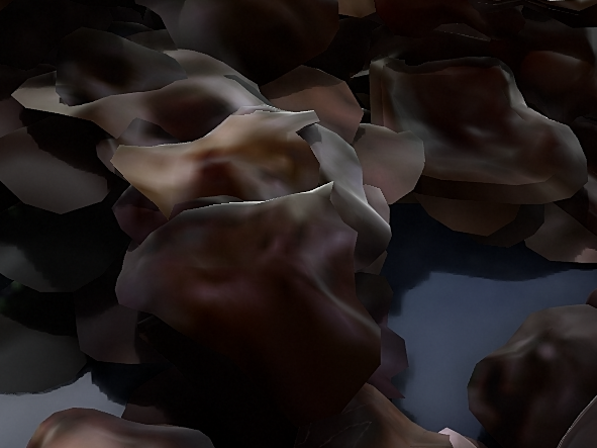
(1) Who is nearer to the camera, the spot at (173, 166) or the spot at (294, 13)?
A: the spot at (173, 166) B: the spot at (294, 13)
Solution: A: the spot at (173, 166)
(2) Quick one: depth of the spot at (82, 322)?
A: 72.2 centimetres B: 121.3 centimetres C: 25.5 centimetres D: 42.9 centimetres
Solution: C: 25.5 centimetres
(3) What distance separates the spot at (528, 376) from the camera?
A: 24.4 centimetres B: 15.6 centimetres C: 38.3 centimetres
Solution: A: 24.4 centimetres
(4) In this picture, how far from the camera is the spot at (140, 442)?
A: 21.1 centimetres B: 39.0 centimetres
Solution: A: 21.1 centimetres
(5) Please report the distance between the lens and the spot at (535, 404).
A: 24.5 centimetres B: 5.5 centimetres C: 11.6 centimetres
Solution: A: 24.5 centimetres
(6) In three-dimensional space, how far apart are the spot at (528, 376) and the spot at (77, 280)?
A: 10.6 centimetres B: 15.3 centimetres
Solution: A: 10.6 centimetres
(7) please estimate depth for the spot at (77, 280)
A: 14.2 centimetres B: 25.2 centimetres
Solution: B: 25.2 centimetres
